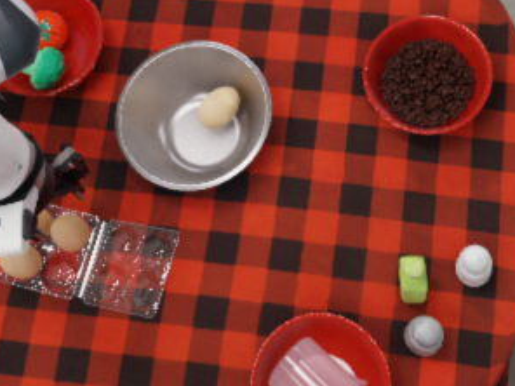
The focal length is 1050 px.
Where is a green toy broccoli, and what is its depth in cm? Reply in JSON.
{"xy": [53, 59], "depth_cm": 140.3}
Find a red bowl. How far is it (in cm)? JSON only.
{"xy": [404, 28], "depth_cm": 137.4}
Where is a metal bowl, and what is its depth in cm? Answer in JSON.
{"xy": [166, 160], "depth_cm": 137.0}
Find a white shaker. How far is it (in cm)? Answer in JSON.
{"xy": [481, 263], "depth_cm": 121.8}
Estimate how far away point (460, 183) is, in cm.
133.1
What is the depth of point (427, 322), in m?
1.198
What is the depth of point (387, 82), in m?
1.369
